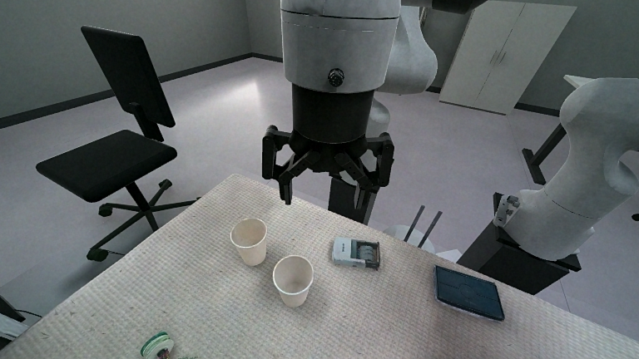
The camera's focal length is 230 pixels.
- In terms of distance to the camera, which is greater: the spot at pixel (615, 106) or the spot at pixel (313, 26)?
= spot at pixel (615, 106)
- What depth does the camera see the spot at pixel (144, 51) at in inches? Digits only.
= 38.3
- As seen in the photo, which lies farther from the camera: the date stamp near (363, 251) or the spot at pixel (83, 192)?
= spot at pixel (83, 192)
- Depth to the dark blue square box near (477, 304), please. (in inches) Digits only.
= 18.1
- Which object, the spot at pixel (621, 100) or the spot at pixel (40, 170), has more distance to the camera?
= spot at pixel (40, 170)
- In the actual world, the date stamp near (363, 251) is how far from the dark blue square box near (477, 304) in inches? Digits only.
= 9.6
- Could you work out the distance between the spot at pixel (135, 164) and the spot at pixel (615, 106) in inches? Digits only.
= 61.9
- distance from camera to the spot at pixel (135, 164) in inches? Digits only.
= 43.3
